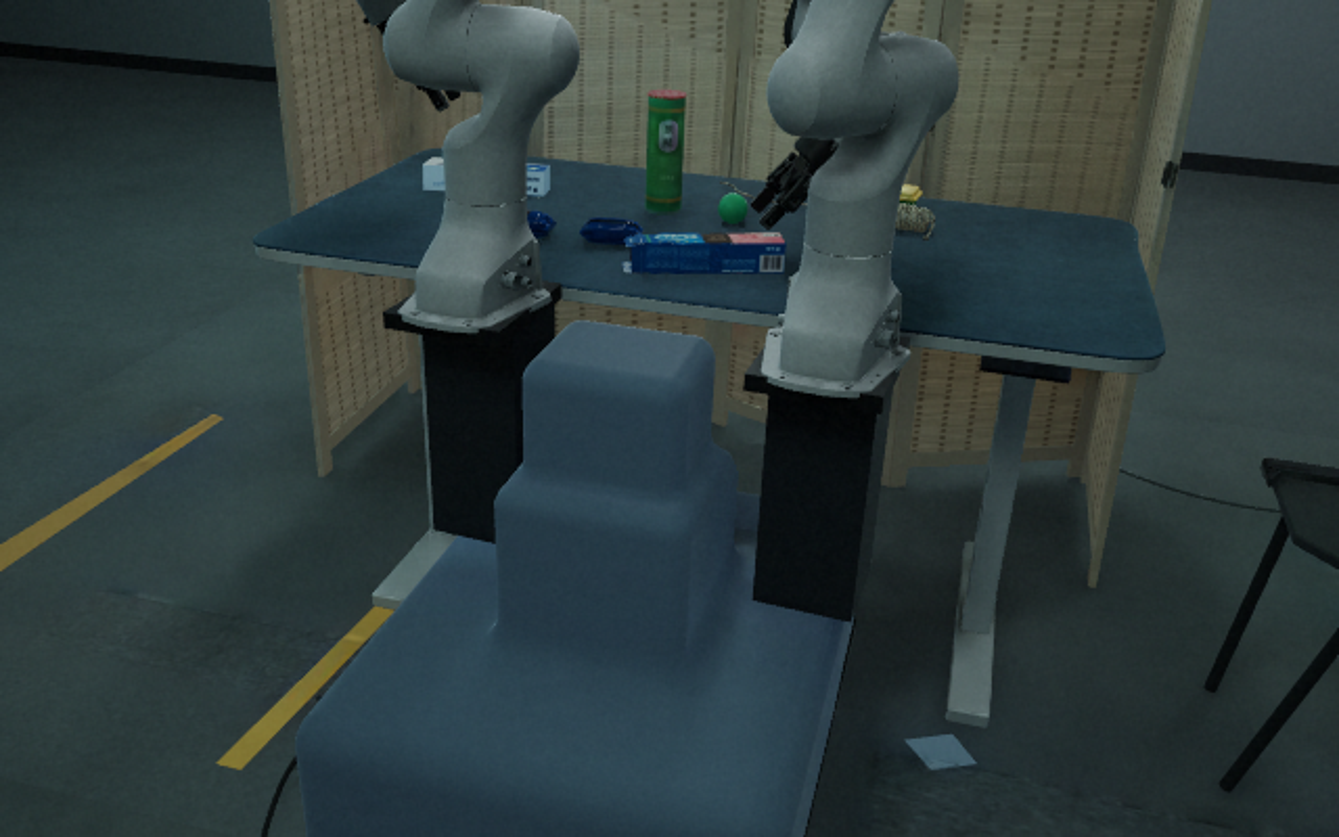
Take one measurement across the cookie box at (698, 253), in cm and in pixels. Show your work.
Real size ~ 23.7 cm
Edge pixels: (630, 253), (784, 253)
Size in pixels = 784 - 630 = 154 px
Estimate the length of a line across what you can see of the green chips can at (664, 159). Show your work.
Real size ~ 20.1 cm
Edge pixels: (662, 215), (667, 98)
Size in pixels = sqrt((667 - 662)**2 + (215 - 98)**2) = 117 px
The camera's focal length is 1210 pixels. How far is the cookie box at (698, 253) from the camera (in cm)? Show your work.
Distance = focal length * real size / size in pixels = 1210 * 23.7 / 154 = 186.2 cm
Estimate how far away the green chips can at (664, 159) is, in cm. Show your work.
Distance = focal length * real size / size in pixels = 1210 * 20.1 / 117 = 207.9 cm
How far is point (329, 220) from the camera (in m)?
2.033
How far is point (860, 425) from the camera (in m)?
1.528
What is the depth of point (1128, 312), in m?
1.771
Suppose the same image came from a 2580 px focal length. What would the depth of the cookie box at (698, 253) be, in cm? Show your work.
Distance = focal length * real size / size in pixels = 2580 * 23.7 / 154 = 397.1 cm
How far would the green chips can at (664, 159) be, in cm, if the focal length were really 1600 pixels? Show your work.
Distance = focal length * real size / size in pixels = 1600 * 20.1 / 117 = 274.9 cm
